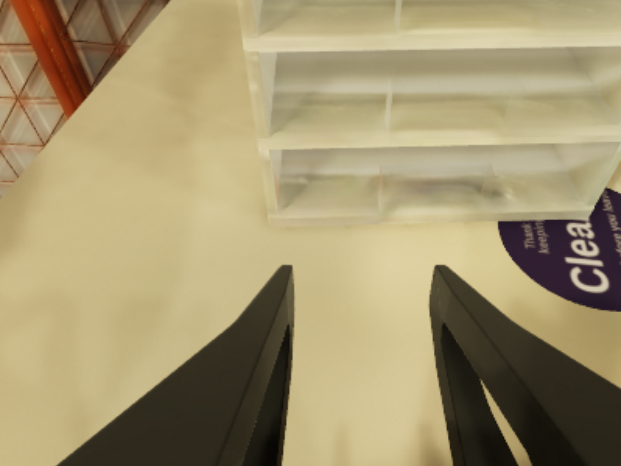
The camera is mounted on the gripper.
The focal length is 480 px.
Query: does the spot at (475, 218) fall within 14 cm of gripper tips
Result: No
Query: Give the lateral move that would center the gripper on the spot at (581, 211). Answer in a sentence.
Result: The left/right displacement of the spot at (581, 211) relative to the tool tip is 6.5 in right.
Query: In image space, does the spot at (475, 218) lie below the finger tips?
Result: No.
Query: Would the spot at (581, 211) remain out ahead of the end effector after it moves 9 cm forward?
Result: Yes
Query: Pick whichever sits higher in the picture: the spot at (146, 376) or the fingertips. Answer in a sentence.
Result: In the picture, the fingertips appear higher than the spot at (146, 376).
